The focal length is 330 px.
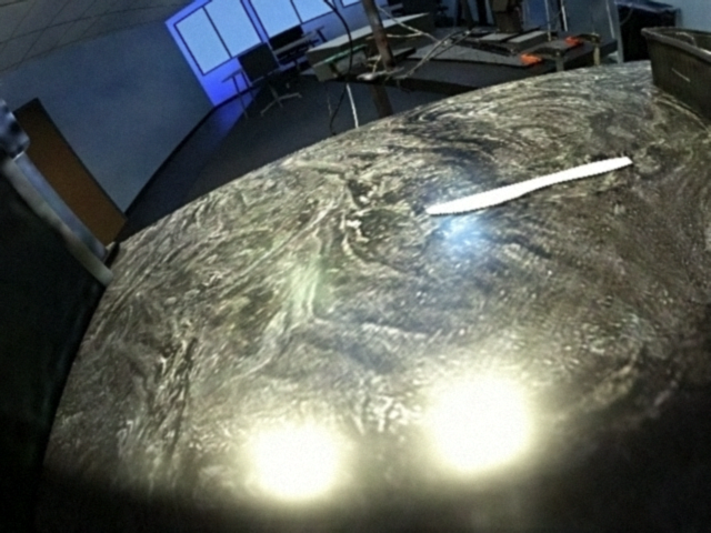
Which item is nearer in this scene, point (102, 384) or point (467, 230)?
point (467, 230)

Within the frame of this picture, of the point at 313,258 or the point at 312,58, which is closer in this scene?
the point at 313,258

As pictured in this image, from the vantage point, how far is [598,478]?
9.3 cm

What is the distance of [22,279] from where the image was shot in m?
0.261

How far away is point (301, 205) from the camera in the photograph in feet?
1.058

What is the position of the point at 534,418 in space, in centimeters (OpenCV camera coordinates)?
(8.3, 7.0, 12.5)

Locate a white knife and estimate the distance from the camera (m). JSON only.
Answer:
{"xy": [492, 197], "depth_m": 0.227}

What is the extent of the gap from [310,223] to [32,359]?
38.1 centimetres

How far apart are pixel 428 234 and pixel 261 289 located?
137mm

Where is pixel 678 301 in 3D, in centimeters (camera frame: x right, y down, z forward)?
(18.2, 2.0, 12.1)

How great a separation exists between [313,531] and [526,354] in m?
0.138

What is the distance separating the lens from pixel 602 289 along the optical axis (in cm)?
14.9

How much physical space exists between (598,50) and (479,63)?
314 mm

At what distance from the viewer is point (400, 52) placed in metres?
0.804

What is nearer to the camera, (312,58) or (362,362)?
(362,362)

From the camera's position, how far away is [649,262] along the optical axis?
5.66 inches

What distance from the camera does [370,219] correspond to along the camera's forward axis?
266 millimetres

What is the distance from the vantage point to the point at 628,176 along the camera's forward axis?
191 millimetres
